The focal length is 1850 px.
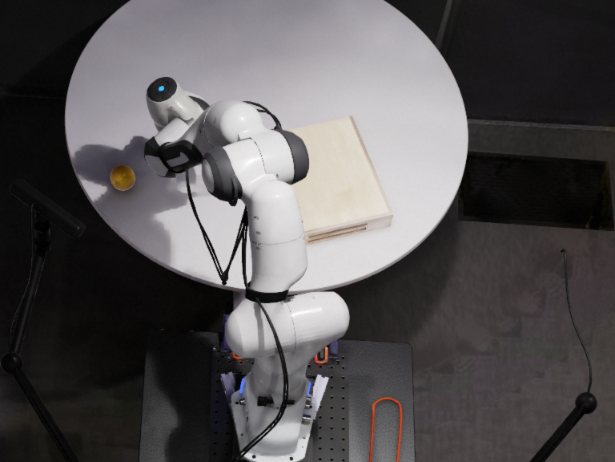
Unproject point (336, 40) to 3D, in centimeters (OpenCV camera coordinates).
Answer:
(7.5, -48.9, 475.0)

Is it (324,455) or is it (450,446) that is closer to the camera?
(324,455)

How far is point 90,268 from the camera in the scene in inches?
203.79

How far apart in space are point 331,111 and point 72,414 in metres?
1.09

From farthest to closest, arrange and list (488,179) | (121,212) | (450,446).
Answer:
(488,179)
(450,446)
(121,212)

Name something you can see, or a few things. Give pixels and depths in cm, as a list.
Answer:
- round yellow-orange fruit (119, 174): 438.8 cm

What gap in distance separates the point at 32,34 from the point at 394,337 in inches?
52.65

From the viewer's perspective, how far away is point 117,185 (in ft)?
14.45

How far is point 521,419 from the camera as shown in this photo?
5.07 meters

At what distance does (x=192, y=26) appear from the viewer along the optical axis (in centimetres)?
472.7

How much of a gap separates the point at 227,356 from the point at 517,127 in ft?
5.91

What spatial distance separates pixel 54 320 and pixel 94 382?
8.73 inches

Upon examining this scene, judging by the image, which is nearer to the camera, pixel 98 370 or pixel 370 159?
pixel 370 159

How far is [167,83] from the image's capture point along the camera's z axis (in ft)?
13.24

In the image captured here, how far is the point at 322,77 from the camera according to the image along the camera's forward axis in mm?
4681

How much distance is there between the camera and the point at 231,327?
368.7 cm

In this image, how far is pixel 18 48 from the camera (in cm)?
530.6

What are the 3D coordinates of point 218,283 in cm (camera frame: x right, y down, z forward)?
(-20.9, 12.3, 432.2)
